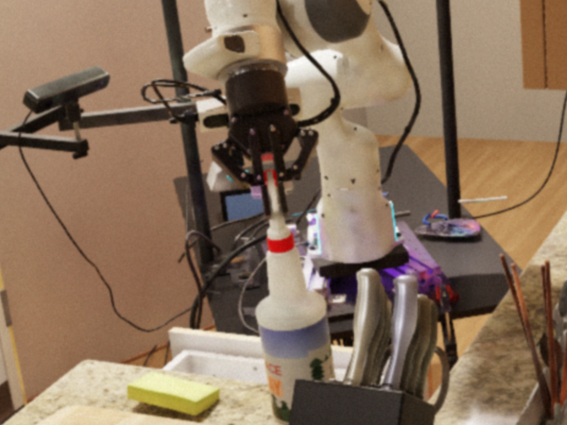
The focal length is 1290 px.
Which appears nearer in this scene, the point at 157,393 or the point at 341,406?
the point at 341,406

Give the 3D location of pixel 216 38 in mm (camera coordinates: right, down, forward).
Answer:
(-78, -203, 1510)

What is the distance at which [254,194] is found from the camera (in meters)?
1.527

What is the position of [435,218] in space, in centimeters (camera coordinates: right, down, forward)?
(32.5, 1.3, 275.3)

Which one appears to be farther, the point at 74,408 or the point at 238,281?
the point at 238,281

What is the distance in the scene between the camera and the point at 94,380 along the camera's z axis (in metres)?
1.949

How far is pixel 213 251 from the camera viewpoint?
264.7 cm

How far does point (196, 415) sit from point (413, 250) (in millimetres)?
873

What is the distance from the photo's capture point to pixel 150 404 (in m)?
1.856

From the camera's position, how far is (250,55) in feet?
5.040

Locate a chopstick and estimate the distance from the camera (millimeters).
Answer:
(541, 386), 1570 millimeters

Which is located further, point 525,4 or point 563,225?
point 563,225

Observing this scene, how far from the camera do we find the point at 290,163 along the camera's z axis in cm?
320.2

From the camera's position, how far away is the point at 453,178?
2683mm

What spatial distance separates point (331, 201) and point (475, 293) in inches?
12.51

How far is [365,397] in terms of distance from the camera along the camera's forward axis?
137.1cm

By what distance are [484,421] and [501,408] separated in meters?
0.042

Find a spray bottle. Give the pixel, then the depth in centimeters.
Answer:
(283, 326), 154.5 centimeters

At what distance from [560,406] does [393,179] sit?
5.031 feet
